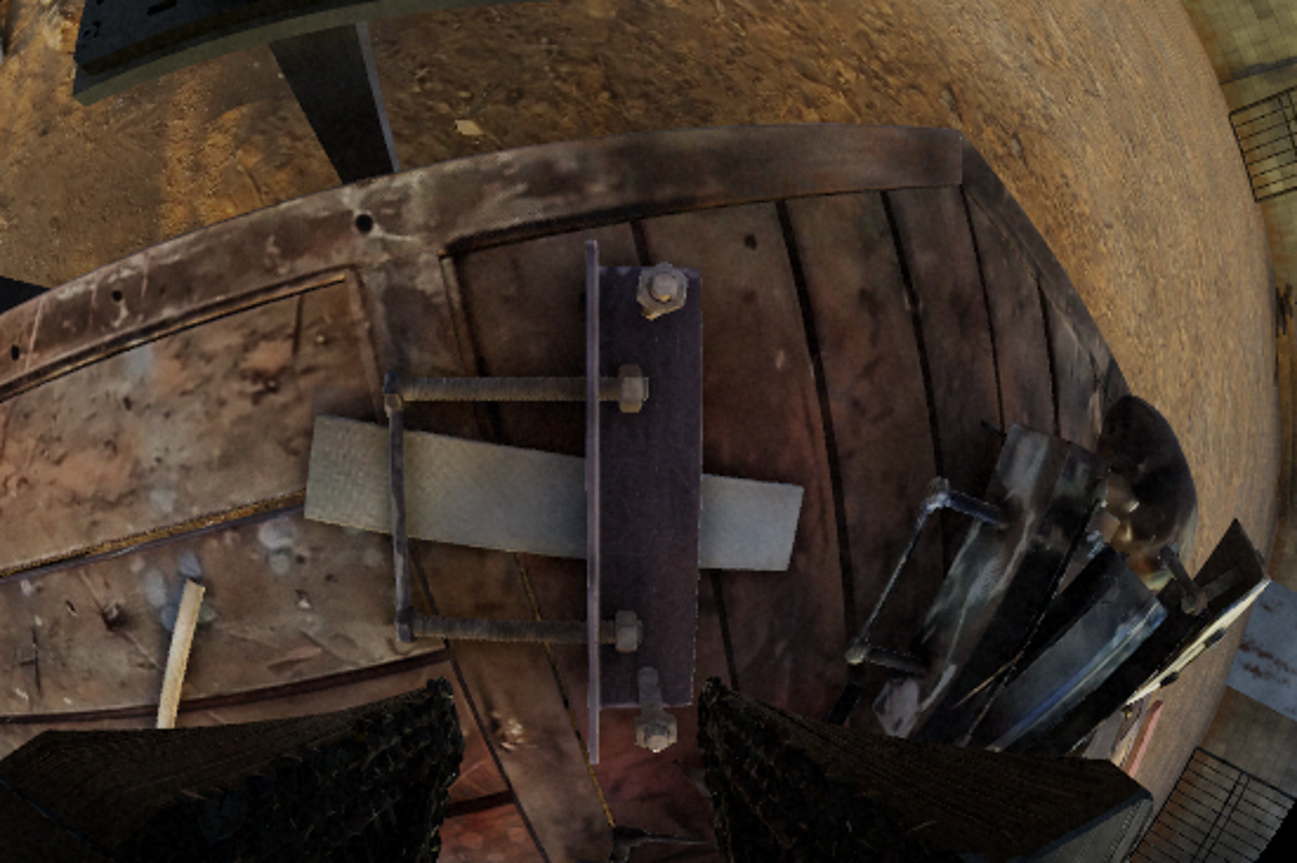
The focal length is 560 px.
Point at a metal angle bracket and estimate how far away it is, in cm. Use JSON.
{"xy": [628, 642], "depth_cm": 16.7}
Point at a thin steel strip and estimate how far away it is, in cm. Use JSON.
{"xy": [550, 510], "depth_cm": 19.1}
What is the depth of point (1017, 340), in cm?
27.0
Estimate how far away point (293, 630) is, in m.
0.171
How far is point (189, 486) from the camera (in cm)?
16.0
